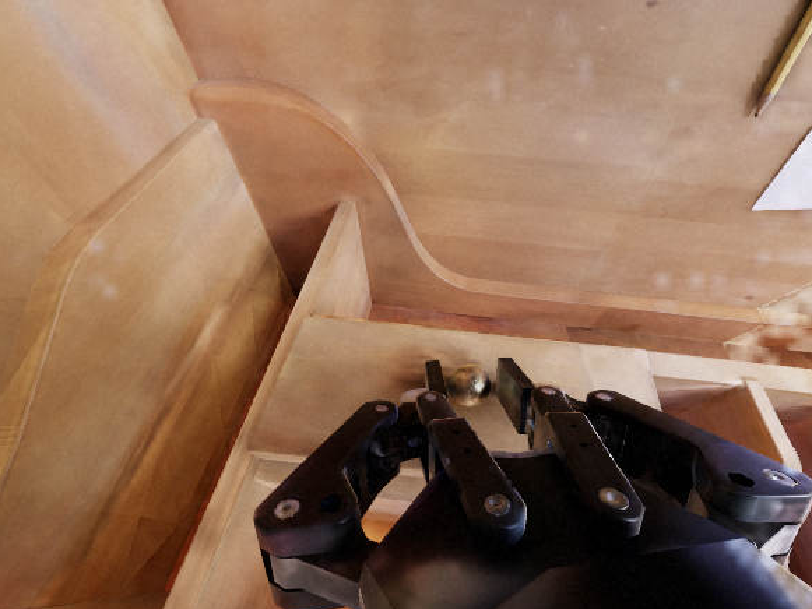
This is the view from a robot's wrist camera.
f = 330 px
The sideways correction needed to align the end effector with the yellow pencil is 19.1 centimeters to the right.
The lateral move that lines the hand up with pixel column 505, row 347 is 2.6 centimeters to the right.
The arm's lateral step to align the jaws with pixel column 635, row 361 is 9.8 centimeters to the right.
In the gripper's forward direction, the gap from the tips to the yellow pencil measures 5.6 centimeters.
To aim directly at the yellow pencil, the end effector must shift, in its own camera frame, up.
The camera sees pixel column 505, row 347 at a depth of 19.4 centimeters.
Viewed through the wrist-mounted camera, pixel column 505, row 347 is displaced vertically from the gripper's boresight by 0.8 centimeters up.
